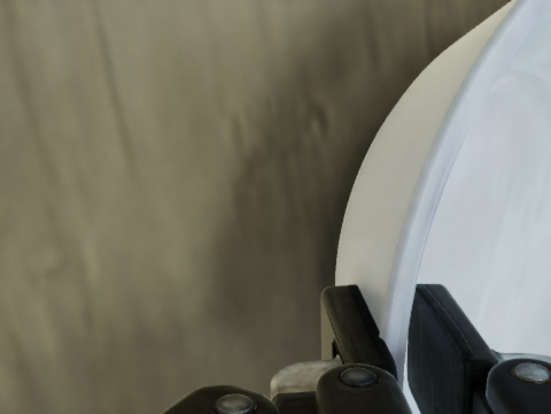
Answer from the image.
Find the distance between the spot at pixel (301,299) and the camera. 19.3 cm
Tell me the distance between the camera and the spot at pixel (518,78). 21.7 cm
Note to self: check how much farther the spot at pixel (362,135) is from the camera than the spot at pixel (20,253). 4.4 cm
Estimate depth: the spot at pixel (450,334). 14.3 cm
The spot at pixel (145,76) is how far from the camera? 15.7 cm
Estimate the camera's range to the spot at pixel (139,25). 15.5 cm
Distance, the spot at pixel (145,76) to the spot at pixel (301,299)? 6.4 cm
